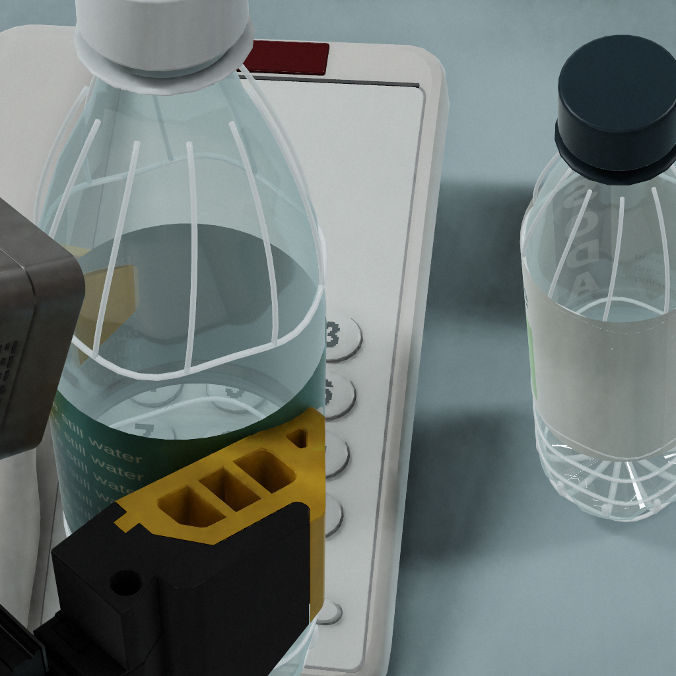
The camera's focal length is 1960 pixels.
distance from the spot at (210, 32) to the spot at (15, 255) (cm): 5
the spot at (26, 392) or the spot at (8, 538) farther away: spot at (8, 538)
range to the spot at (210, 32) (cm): 34
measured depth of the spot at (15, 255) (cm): 32
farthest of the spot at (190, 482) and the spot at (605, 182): spot at (605, 182)
